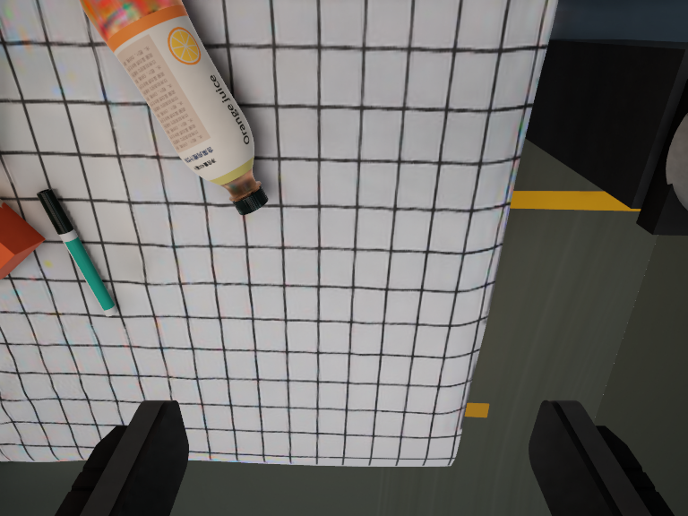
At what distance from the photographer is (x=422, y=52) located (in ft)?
1.174

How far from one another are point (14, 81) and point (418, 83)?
354mm

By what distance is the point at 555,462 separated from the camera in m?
0.094

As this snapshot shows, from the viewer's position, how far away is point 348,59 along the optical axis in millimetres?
362

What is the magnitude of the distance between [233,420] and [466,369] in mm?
312

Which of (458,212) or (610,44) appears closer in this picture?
(458,212)

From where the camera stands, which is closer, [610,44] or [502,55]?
[502,55]

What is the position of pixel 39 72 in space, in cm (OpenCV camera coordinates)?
(-26.5, -16.2, 37.4)

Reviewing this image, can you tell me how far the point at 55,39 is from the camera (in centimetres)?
36.1

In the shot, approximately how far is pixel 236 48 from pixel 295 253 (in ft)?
0.646

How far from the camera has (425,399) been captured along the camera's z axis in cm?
54.5

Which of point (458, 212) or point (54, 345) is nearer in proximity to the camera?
point (458, 212)

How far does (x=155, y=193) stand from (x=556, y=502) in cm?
42.0

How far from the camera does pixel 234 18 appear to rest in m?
0.350

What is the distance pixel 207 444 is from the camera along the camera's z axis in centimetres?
59.8

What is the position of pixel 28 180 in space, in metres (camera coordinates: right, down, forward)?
(-0.310, -0.076, 0.421)

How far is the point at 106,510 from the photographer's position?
0.246ft
